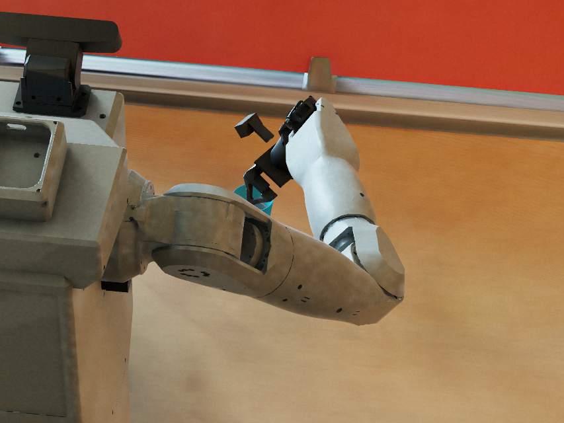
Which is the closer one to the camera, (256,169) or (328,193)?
(328,193)

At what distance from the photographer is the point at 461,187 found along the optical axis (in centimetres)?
364.2

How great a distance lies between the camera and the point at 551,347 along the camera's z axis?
333.4cm

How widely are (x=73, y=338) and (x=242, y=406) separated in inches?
33.47

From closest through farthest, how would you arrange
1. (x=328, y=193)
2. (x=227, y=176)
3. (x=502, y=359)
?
1. (x=328, y=193)
2. (x=502, y=359)
3. (x=227, y=176)

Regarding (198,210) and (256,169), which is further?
(256,169)

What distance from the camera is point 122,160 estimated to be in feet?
7.828

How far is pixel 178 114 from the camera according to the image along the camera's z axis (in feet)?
12.423

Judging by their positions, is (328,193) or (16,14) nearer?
(16,14)

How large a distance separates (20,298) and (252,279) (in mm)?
371

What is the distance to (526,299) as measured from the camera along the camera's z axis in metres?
3.421

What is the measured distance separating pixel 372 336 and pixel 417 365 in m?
0.103

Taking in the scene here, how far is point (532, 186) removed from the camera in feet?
11.970

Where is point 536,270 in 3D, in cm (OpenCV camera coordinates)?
(46.5, 10.8, 347.7)

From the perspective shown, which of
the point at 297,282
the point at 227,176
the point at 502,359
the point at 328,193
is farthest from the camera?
the point at 227,176

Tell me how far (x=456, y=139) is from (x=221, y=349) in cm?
72.9

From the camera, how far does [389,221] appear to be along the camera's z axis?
3.568 meters

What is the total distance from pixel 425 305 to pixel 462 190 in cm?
32.2

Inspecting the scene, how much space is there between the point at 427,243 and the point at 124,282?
1038mm

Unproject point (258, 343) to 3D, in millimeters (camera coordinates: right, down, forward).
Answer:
(-40, 230, 3330)

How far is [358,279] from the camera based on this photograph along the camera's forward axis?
2.789m

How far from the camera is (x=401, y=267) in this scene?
2920mm

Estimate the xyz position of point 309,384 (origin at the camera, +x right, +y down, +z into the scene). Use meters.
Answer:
(0.048, 0.296, 3.261)
